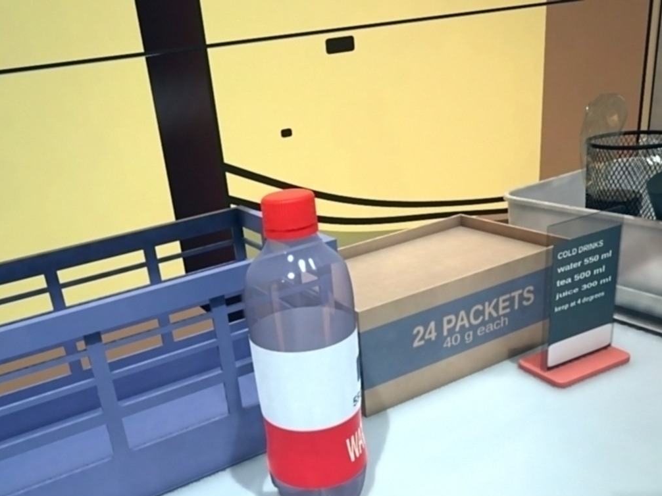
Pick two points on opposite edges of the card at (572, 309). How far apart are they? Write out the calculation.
True size ≈ 12.9 cm
Edge pixels: (569, 219), (575, 383)
Size in the image = √((575 - 569)² + (383 - 219)²) = 164 px
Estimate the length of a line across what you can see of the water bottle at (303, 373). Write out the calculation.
True size ≈ 6.0 cm
Edge pixels: (256, 379), (359, 367)
Size in the image = √((359 - 256)² + (379 - 367)²) = 104 px
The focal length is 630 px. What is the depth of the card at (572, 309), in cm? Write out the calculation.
Depth = focal length · true size / size in the image = 630 · 12.9 / 164 = 49.6 cm
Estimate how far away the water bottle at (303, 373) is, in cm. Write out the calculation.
Depth = focal length · true size / size in the image = 630 · 6.0 / 104 = 36.3 cm
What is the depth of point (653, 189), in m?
0.54
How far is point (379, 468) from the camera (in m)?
0.43
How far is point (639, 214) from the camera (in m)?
0.68
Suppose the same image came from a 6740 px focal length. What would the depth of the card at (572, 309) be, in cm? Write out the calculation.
Depth = focal length · true size / size in the image = 6740 · 12.9 / 164 = 530.2 cm
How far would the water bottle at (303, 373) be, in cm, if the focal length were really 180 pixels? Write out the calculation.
Depth = focal length · true size / size in the image = 180 · 6.0 / 104 = 10.4 cm
